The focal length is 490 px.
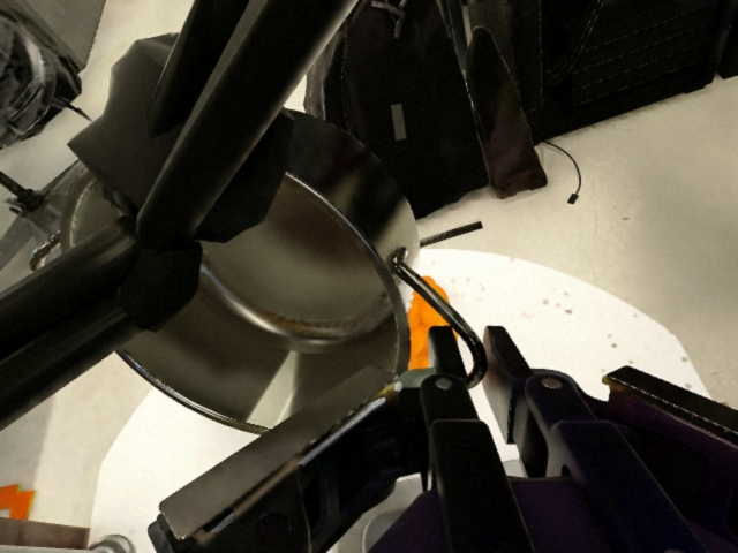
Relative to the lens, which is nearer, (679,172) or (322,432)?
(322,432)

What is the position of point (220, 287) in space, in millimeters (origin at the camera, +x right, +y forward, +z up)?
(-75, 246, -6)

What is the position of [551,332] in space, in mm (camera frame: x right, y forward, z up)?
(110, 294, -34)

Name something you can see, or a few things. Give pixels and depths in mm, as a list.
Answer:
- dark bag (497, 123): 917 mm

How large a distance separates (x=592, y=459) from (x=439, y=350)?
6.1 cm

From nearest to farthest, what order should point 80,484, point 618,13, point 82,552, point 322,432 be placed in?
point 322,432, point 82,552, point 618,13, point 80,484

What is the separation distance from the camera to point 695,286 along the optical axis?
2.748ft

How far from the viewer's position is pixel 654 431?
112mm

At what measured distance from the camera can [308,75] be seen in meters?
1.14

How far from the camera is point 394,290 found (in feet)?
0.47

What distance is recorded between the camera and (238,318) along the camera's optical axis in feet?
0.81

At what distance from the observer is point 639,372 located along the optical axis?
11.9 centimetres

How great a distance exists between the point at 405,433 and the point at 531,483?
0.108ft

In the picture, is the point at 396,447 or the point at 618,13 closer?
the point at 396,447

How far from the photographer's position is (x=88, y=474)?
1022mm

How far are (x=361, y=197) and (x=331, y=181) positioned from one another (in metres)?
0.01

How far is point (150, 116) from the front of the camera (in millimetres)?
40

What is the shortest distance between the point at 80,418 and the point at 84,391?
67 millimetres
